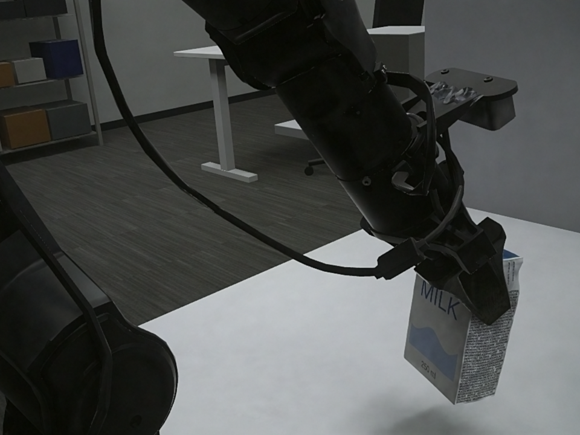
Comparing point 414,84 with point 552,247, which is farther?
point 552,247

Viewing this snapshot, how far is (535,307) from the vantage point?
26.04 inches

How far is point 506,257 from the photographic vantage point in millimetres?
426

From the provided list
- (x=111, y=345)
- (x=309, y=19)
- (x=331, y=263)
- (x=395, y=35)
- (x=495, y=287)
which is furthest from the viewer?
(x=395, y=35)

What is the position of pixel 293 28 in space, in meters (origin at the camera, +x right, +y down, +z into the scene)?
(0.002, -0.096, 0.328)

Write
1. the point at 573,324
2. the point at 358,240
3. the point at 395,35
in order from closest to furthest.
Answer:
the point at 573,324 < the point at 358,240 < the point at 395,35

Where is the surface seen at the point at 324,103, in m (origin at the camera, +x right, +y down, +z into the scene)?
(0.019, -0.063, 0.356)

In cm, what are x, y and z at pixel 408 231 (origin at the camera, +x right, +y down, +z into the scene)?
(7.3, 0.9, 39.7)

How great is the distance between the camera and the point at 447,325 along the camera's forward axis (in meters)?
0.447

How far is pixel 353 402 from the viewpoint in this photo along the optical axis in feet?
1.752

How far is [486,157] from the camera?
0.907 metres

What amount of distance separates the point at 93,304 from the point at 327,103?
171mm

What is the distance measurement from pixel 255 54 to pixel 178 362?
0.360 meters

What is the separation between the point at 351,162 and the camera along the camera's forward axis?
1.229ft

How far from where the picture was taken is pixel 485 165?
0.911 meters

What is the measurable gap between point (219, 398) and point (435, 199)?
0.287m

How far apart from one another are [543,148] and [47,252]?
0.741m

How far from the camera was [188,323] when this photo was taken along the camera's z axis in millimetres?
680

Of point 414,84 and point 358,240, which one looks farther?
point 358,240

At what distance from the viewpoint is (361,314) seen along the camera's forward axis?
673 millimetres

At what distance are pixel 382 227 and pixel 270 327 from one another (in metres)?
0.286

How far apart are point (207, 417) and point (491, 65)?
59.8cm

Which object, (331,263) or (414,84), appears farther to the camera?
(331,263)
